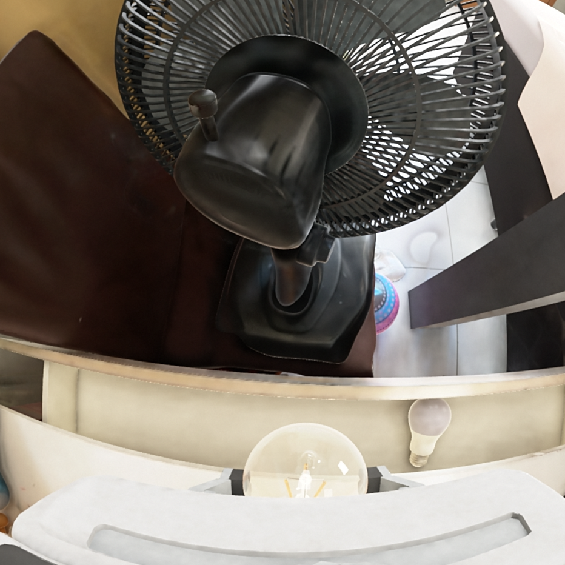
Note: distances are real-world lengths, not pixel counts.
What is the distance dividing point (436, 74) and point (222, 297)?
512mm

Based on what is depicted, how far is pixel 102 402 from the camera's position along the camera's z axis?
0.407 metres

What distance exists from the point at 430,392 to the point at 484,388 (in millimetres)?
74

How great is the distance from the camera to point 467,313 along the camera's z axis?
0.635 metres

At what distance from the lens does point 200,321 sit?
0.595 m

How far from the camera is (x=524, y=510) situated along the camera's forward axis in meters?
0.061

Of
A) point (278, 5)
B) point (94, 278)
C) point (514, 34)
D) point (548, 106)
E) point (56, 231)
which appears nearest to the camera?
point (278, 5)

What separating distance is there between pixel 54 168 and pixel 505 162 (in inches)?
51.06

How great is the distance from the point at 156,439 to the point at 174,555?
397mm

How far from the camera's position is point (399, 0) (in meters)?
0.173

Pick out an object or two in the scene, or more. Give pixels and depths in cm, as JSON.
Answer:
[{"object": "black electric fan", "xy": [294, 285], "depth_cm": 37.3}, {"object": "light bulb", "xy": [423, 430], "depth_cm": 33.1}]

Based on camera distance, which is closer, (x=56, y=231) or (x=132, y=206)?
(x=56, y=231)

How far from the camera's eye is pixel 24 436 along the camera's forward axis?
285 mm

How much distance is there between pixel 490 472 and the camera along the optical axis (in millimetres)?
97

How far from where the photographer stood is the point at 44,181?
0.331m

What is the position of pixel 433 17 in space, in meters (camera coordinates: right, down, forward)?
(0.107, -0.196, 0.146)

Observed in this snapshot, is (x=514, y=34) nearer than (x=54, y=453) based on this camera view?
No

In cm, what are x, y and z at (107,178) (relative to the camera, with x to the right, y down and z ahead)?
(-29.3, -17.5, 43.7)
